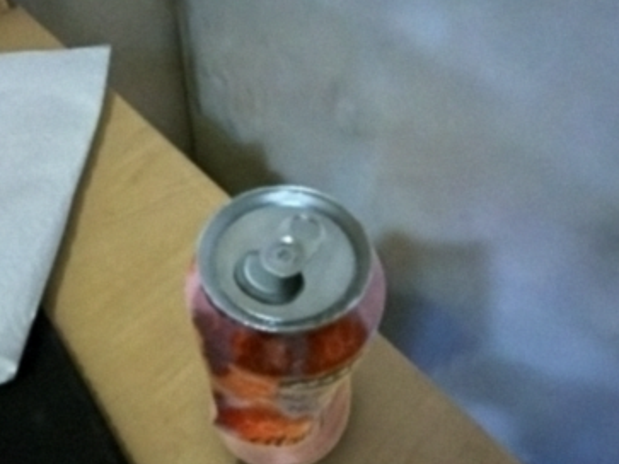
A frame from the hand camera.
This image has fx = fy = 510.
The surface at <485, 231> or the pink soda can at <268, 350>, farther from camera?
The surface at <485, 231> is deeper.
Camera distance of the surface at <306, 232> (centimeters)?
Depth: 16.3 cm.
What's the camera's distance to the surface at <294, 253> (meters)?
Approximately 0.157 m.
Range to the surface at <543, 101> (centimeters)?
Depth: 51.5 cm.
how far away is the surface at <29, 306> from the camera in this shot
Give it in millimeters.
I'd say 256 mm.
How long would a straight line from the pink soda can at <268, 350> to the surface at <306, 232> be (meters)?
0.040 m
